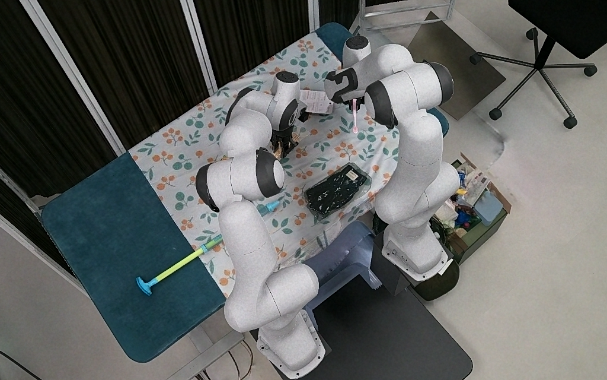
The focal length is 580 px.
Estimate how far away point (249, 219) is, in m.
1.326
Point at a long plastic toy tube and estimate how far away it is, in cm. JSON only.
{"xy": [213, 242], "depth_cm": 192.0}
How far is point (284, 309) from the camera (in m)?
1.458
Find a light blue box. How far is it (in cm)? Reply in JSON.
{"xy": [487, 208], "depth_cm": 246.3}
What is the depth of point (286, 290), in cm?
145.1
